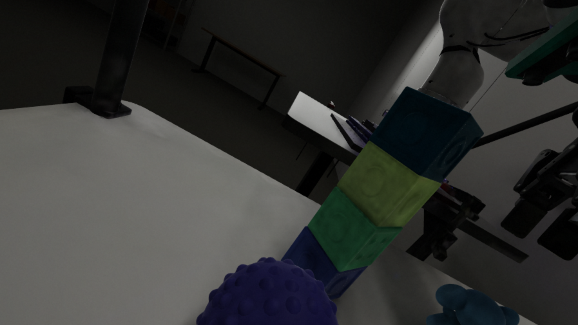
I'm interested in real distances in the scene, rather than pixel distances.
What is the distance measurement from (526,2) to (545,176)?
46.7 cm

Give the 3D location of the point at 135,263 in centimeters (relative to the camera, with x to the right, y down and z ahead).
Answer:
(-11.5, 7.6, 18.1)

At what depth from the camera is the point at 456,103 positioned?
1.735ft

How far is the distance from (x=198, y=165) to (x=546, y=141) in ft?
4.369

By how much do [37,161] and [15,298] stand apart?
0.129 metres

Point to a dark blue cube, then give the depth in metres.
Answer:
(429, 147), 0.171 metres

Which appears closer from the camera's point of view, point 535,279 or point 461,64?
point 461,64

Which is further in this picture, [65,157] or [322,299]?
[65,157]

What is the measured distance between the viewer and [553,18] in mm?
262

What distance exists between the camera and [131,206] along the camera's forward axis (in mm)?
221

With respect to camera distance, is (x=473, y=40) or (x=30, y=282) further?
(x=473, y=40)

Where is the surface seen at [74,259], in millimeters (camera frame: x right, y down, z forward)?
(-145, 65, 163)

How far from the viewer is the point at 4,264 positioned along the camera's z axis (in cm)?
14.3

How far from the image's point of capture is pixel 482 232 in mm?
478

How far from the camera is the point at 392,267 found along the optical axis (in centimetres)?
37.1

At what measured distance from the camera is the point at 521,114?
3.621ft

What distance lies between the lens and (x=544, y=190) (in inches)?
9.53

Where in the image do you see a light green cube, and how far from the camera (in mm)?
(388,203), 186 mm

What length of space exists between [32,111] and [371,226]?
14.55 inches
